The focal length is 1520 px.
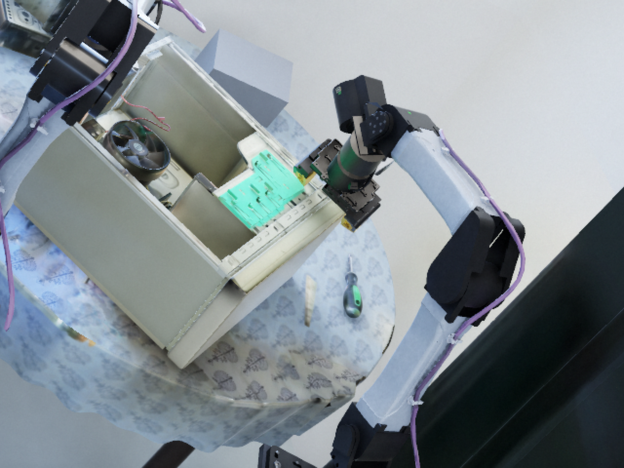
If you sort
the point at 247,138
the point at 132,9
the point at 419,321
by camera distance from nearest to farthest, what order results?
the point at 132,9
the point at 419,321
the point at 247,138

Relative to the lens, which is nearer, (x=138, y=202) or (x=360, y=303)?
(x=138, y=202)

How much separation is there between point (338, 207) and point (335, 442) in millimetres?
411

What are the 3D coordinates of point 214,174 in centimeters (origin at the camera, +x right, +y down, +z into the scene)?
(-15.3, -9.4, 240.0)

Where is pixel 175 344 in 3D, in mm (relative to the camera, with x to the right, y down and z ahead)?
(-188, 152, 2095)

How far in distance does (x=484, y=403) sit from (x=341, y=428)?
61.2 cm

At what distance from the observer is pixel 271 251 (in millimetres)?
2114

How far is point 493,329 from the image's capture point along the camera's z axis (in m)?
2.591

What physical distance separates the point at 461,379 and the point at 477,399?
52mm

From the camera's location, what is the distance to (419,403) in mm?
2008

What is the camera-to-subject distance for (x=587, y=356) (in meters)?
2.418

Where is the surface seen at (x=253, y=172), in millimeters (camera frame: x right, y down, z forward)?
(-85, -91, 2242)

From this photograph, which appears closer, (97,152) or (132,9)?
(132,9)

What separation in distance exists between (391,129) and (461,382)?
725mm

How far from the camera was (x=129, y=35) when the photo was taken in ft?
5.493

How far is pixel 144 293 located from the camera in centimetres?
209.4

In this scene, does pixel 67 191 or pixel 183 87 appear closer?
pixel 67 191

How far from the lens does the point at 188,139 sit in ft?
7.869

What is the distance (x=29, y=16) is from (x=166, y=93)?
24.3 centimetres

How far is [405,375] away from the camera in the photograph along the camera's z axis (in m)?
1.990

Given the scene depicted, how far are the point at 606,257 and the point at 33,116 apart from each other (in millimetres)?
1051

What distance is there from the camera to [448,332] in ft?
6.433

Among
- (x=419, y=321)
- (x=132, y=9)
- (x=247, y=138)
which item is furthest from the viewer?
(x=247, y=138)
